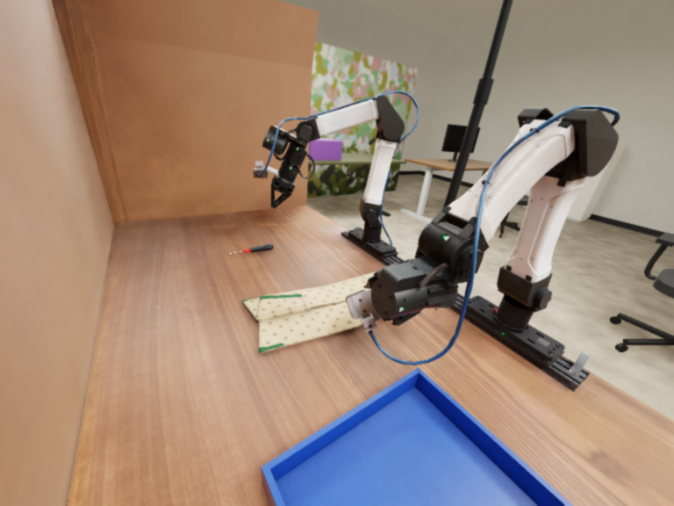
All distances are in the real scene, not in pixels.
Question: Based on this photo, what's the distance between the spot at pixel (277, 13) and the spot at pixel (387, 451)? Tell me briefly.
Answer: Looks like 1331 mm.

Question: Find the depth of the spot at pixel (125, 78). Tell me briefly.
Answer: That's 882 mm.

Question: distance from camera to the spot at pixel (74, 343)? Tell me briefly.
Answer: That's 416 mm.

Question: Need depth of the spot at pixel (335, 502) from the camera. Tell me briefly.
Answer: Maybe 332 mm.

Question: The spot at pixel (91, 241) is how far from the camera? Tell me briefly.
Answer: 644 mm, roughly.

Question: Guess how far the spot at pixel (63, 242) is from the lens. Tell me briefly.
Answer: Estimated at 455 mm.

